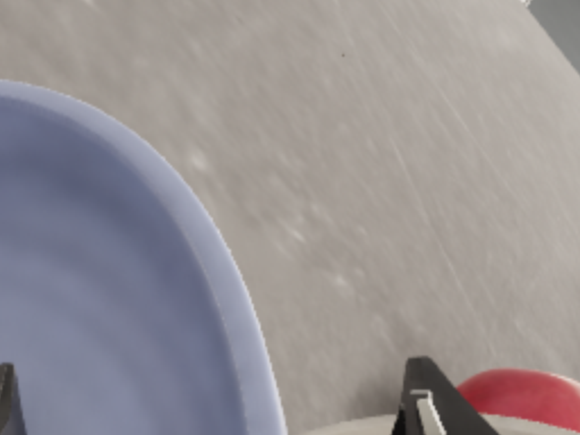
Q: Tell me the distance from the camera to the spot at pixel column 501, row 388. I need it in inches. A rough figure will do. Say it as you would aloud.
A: seventeen inches
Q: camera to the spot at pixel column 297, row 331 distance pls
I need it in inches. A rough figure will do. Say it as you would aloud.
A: eighteen inches
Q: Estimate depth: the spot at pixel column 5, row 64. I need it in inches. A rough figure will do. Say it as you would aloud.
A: sixteen inches
